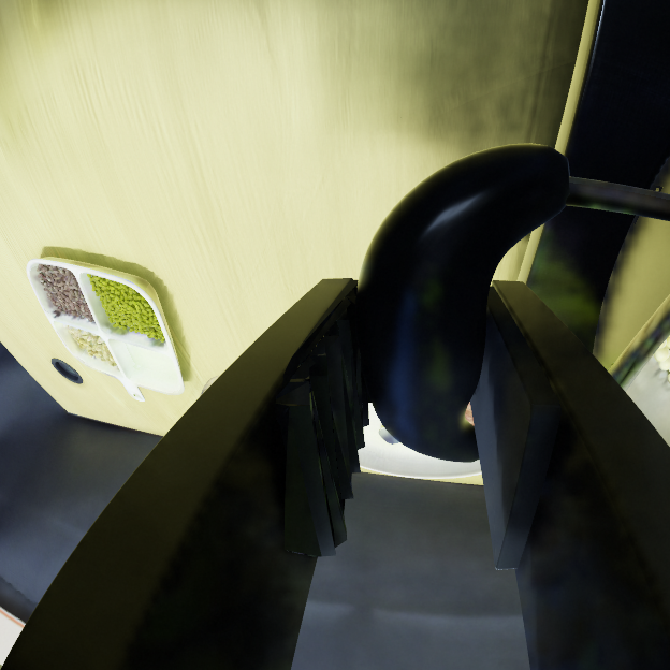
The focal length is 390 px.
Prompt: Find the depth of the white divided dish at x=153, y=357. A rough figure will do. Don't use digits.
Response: Thirty-eight centimetres.

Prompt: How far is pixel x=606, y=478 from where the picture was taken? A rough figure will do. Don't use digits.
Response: Two centimetres.

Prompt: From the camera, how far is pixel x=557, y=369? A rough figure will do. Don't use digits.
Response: Four centimetres.

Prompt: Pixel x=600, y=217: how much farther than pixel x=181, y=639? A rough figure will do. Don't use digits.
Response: Ten centimetres.

